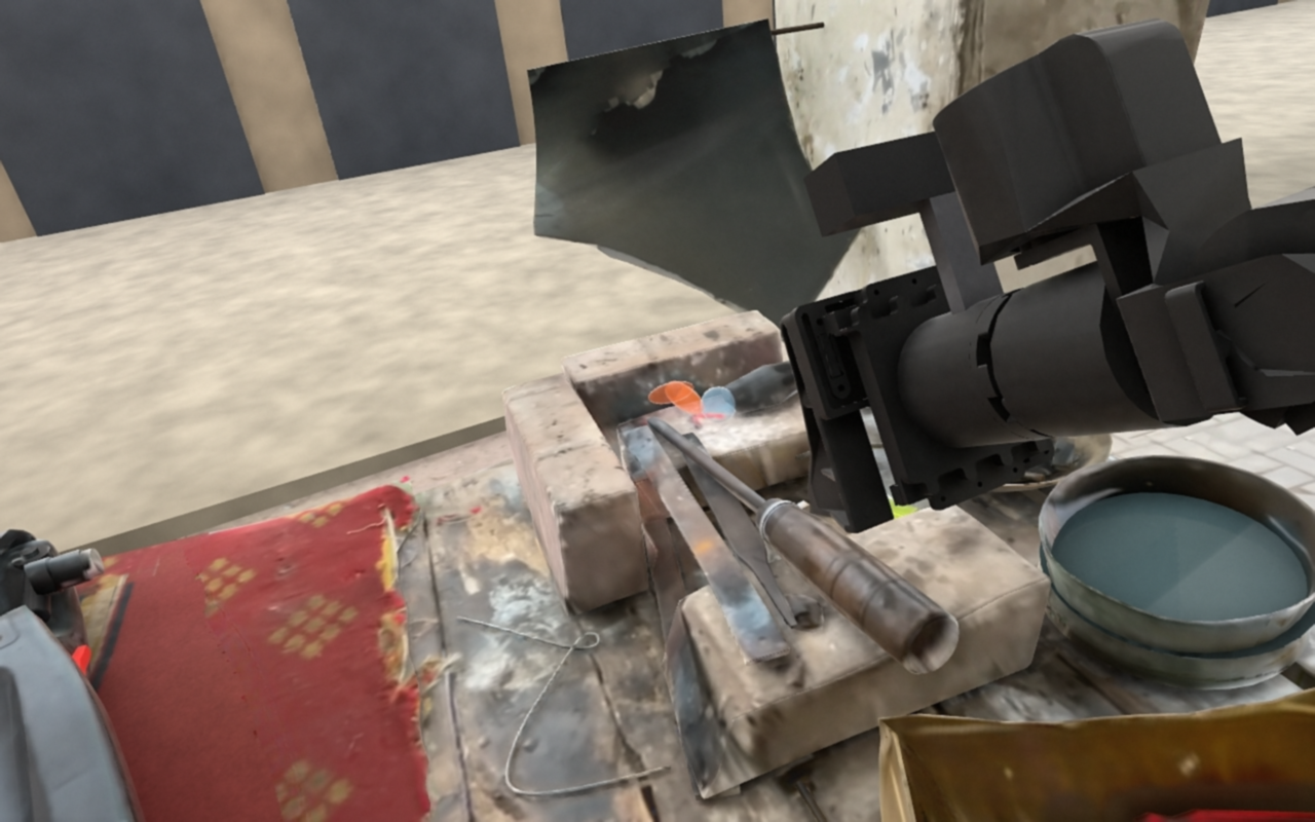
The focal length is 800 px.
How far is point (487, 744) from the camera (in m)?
0.492
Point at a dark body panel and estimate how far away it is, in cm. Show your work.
Position in the image: (710, 209)
Edge pixels: (533, 224), (809, 165)
Apparent size = √((809 − 533)² + (224 − 165)²) = 282 px
Real size ≈ 32.6 cm
Depth = focal length × real size / apparent size = 800 × 32.6 / 282 = 92.5 cm
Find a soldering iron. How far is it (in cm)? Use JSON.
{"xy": [877, 608], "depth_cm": 41.7}
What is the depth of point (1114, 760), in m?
0.387
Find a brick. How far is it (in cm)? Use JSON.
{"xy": [550, 426], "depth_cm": 63.1}
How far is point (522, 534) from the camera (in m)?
0.676
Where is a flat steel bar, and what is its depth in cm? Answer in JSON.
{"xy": [743, 608], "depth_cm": 47.8}
